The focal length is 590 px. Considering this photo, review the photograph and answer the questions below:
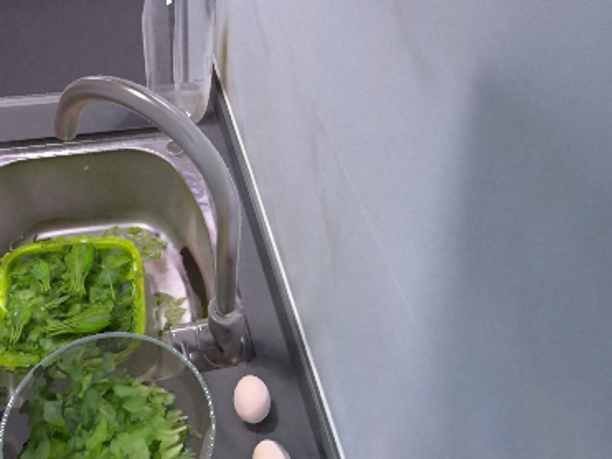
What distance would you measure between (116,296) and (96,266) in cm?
6.4

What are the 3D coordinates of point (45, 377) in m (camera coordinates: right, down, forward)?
(-0.269, 0.151, 0.582)

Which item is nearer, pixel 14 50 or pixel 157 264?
pixel 157 264

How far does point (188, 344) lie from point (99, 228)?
459mm

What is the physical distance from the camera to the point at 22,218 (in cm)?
101.4

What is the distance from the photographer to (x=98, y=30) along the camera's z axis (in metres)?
1.727

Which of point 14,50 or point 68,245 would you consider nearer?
point 68,245

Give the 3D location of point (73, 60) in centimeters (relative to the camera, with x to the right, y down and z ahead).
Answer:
(-72.8, -52.5, 177.7)

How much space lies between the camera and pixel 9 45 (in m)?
1.674

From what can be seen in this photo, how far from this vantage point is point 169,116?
493 mm

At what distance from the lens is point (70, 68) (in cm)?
179.6

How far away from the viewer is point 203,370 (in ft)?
2.460

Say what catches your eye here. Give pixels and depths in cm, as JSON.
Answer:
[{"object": "clear pump bottle", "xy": [175, 27], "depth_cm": 82.6}, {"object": "steel tap spout", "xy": [220, 349], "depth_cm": 72.2}]

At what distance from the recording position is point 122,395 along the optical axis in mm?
581

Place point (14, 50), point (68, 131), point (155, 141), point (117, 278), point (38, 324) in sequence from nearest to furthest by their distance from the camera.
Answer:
point (68, 131) → point (38, 324) → point (117, 278) → point (155, 141) → point (14, 50)

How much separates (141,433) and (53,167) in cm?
56.2

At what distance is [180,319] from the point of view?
97.7cm

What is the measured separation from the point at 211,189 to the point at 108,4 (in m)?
1.397
